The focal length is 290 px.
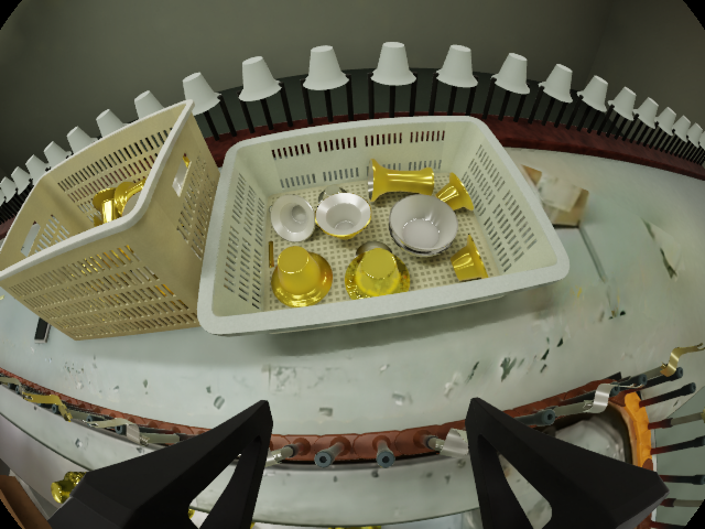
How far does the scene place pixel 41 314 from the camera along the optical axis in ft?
1.098

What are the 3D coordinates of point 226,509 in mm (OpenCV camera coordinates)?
(-42, 82, 67)

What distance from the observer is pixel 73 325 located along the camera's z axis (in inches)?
15.09

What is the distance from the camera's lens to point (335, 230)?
47.1cm

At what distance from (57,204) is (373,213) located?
0.746 m

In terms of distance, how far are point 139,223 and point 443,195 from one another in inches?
18.63

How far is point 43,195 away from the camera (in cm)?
37.7

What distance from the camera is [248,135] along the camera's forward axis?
2.178ft

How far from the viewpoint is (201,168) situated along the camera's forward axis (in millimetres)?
426

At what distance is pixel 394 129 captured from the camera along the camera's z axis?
499 mm

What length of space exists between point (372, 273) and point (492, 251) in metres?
0.238

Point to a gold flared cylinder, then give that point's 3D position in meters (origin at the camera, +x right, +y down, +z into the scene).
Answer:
[376, 181], at (0.041, -0.144, 0.491)

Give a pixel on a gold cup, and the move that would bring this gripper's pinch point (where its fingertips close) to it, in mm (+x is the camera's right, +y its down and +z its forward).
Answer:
(306,285), offset (-76, -25, 338)

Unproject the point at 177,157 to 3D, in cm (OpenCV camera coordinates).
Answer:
(-24.9, -15.3, 34.5)

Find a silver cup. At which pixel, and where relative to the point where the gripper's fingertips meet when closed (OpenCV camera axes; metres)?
(297, 225), offset (-0.107, -0.130, 0.429)

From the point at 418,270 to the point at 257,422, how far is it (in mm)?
414

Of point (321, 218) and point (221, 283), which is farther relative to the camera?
point (321, 218)

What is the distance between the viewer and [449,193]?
1.625ft

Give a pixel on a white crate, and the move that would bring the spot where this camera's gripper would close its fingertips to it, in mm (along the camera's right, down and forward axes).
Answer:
(275,319), offset (-92, 3, 214)

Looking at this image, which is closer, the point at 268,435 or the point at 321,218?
the point at 268,435

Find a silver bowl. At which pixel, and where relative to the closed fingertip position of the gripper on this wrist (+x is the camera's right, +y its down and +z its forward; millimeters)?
(435, 222), offset (139, -132, 393)

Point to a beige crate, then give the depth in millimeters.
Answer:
(159, 236), 288 millimeters
